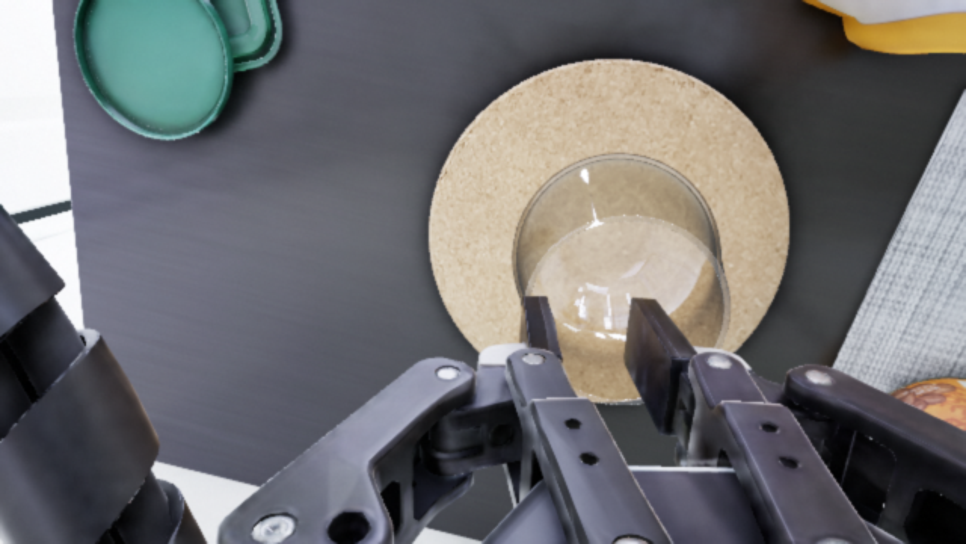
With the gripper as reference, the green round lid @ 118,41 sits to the left.
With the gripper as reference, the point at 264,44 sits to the left.
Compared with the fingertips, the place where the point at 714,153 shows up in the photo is higher.
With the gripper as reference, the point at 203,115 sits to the left.
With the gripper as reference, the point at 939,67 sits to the right.
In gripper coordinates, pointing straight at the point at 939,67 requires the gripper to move up.
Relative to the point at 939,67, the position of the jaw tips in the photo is lower.
